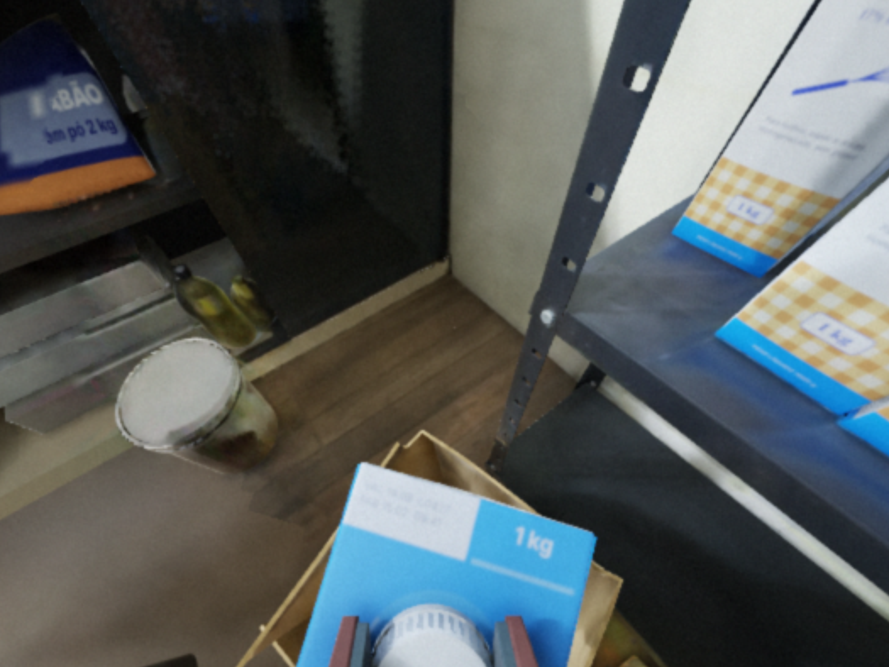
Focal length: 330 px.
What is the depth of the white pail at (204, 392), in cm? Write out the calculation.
Physical size ≈ 20.2 cm
Edge pixels: (183, 458), (220, 344)
Size in pixels = √((220 − 183)² + (458 − 344)²) = 120 px
Depth = focal length × physical size / size in pixels = 330 × 20.2 / 120 = 55.5 cm
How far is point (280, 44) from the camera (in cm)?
44.1
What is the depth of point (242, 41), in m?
0.42
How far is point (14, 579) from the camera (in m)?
0.60
